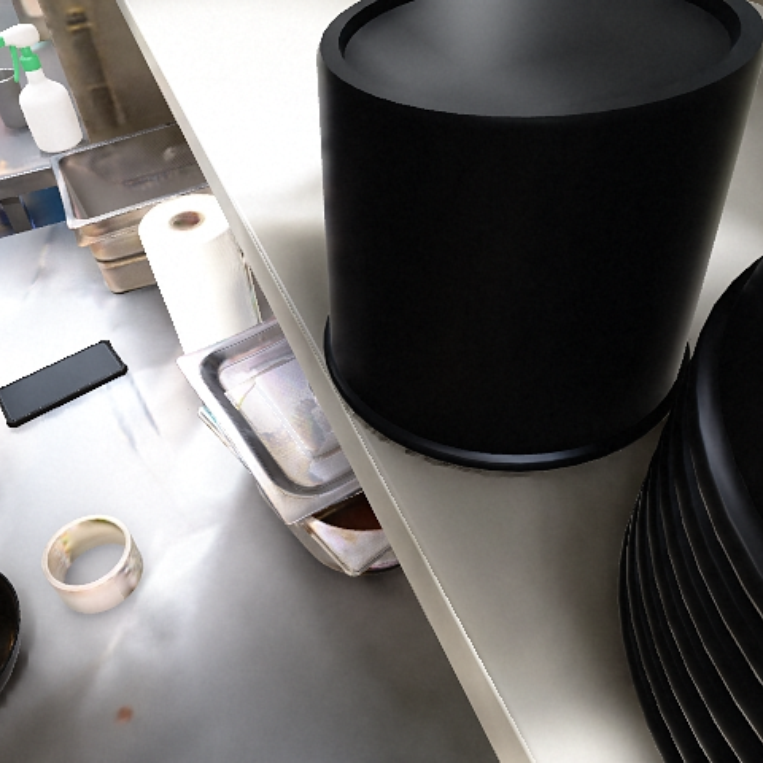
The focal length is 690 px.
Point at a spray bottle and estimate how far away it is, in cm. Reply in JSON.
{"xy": [58, 120], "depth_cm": 130.5}
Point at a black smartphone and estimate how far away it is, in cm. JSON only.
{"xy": [65, 374], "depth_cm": 95.1}
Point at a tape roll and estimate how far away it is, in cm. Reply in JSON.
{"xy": [112, 533], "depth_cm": 74.4}
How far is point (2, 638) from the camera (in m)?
0.68
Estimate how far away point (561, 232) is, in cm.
12.8
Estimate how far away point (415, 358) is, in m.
0.16
